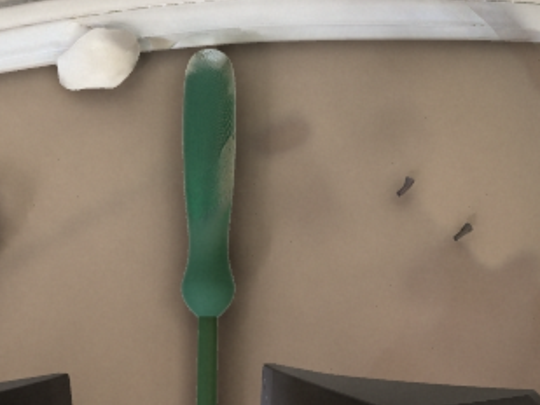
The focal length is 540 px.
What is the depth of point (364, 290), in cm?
21.0
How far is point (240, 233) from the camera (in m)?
0.22
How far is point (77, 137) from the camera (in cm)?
23.1
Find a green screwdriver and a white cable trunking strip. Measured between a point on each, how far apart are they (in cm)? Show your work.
Green screwdriver: at (219, 126), depth: about 20.8 cm
White cable trunking strip: at (519, 18), depth: about 23.7 cm
Difference across the image: about 17.5 cm
Depth difference = 23.7 - 20.8 = 2.9 cm
Straight-line distance = sqrt(difference across the image^2 + depth difference^2) = sqrt(17.5^2 + 2.9^2) = 17.7 cm
